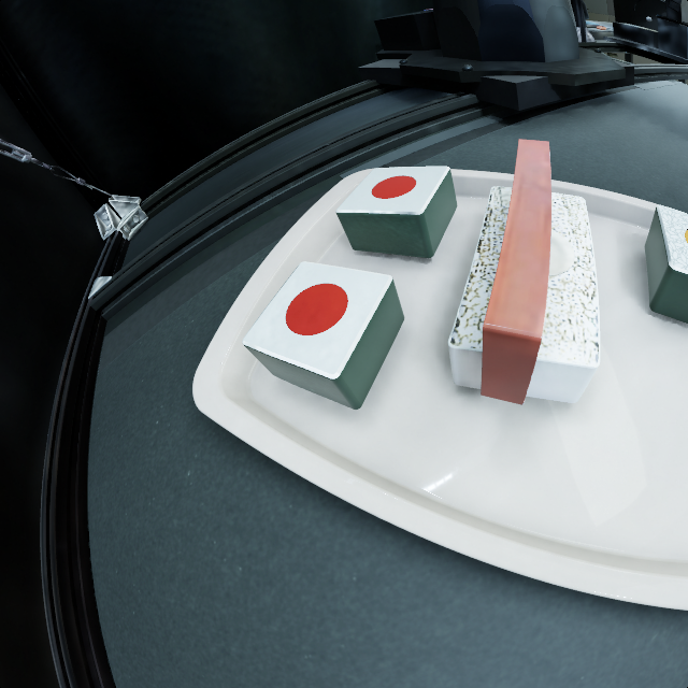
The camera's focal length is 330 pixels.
Operator: I want to know how far the toy salmon slice at pixel <524, 254> is from the camera. Use metres. Reply in plain English.
Robot: Approximately 0.054 m.
Operator: The spot at <642, 427> and the toy salmon slice at pixel <524, 254>: distance in metres? Reply in plain English.
Robot: That's roughly 0.064 m.
Operator: i need the depth for the spot at <287, 593>
Use metres. Reply in plain English.
Robot: 0.077 m, roughly.
Operator: Say the depth of the spot at <592, 446>. Use metres. Reply in plain English.
Robot: It's 0.069 m away.
Operator: Nearer to camera: the spot at <285, 654>, or the sushi slice at pixel <398, 202>? Reply in plain English.
Robot: That's the spot at <285, 654>.
